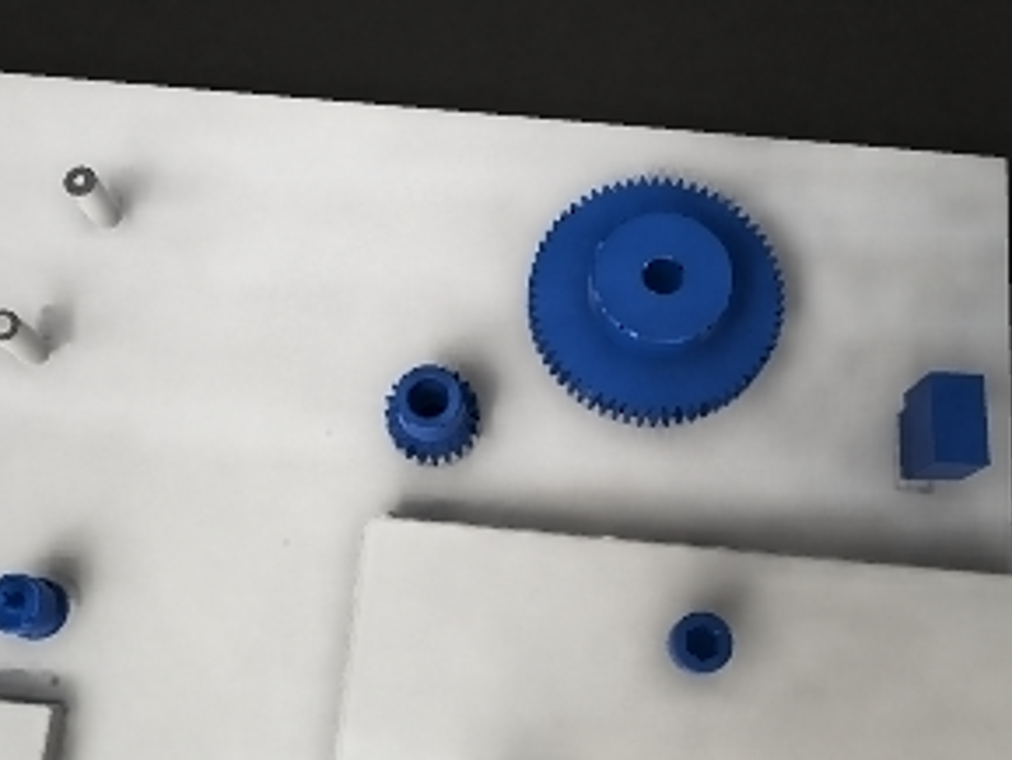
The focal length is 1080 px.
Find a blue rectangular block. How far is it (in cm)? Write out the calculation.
Position in the image: (929, 429)
Edge pixels: (940, 371), (946, 479)
Size in pixels = √((946 - 940)² + (479 - 371)²) = 108 px
True size ≈ 2.4 cm
Depth = focal length · true size / size in pixels = 1080 · 2.4 / 108 = 24.0 cm
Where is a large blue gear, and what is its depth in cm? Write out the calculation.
Position in the image: (705, 316)
Edge pixels: (528, 301), (784, 301)
Size in pixels = 784 - 528 = 256 px
True size ≈ 6.2 cm
Depth = focal length · true size / size in pixels = 1080 · 6.2 / 256 = 26.2 cm
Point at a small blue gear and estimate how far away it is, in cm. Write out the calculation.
Position in the image: (411, 394)
Edge pixels: (432, 365), (432, 462)
Size in pixels = 462 - 365 = 97 px
True size ≈ 2.3 cm
Depth = focal length · true size / size in pixels = 1080 · 2.3 / 97 = 25.6 cm
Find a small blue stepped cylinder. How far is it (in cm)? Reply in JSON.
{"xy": [40, 597], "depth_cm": 24.0}
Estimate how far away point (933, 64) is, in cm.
29.6
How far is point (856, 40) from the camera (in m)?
0.30
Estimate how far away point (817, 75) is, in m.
0.29
